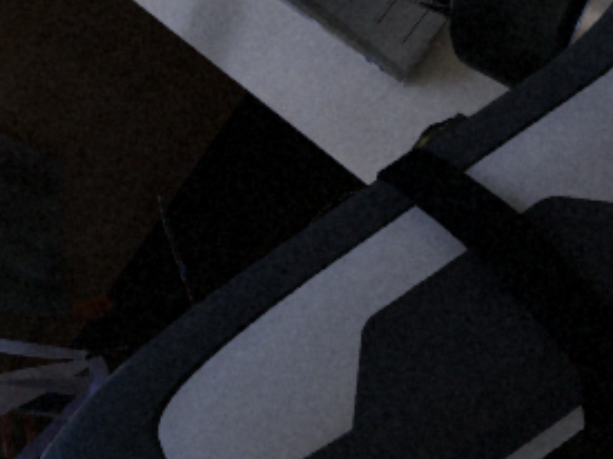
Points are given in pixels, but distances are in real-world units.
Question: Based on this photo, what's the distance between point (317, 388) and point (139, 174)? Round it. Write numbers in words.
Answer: Five feet

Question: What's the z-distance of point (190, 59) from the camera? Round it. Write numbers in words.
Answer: Five feet

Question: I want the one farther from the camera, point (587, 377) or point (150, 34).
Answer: Point (150, 34)

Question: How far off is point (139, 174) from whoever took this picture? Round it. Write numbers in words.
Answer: Five feet

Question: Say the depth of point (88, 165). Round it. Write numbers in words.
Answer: Five feet

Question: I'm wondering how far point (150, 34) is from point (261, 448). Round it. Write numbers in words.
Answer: Four feet

